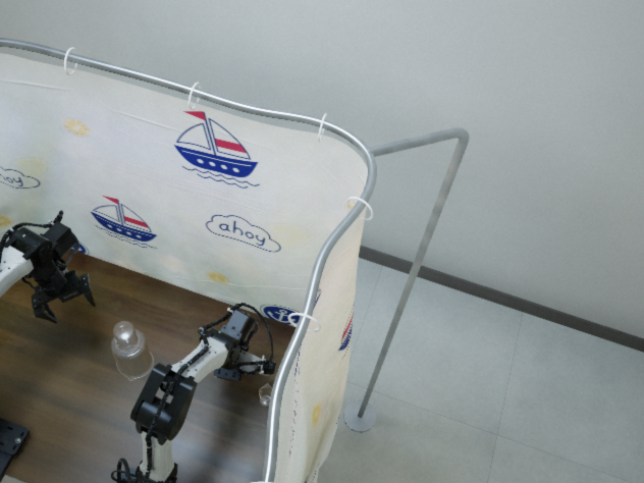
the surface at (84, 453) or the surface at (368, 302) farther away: the surface at (368, 302)
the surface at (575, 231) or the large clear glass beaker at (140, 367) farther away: the surface at (575, 231)
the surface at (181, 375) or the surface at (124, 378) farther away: the surface at (124, 378)
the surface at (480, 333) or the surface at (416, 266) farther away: the surface at (480, 333)
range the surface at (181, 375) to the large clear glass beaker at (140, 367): 1.5 feet
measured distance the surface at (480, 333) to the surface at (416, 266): 4.2 feet
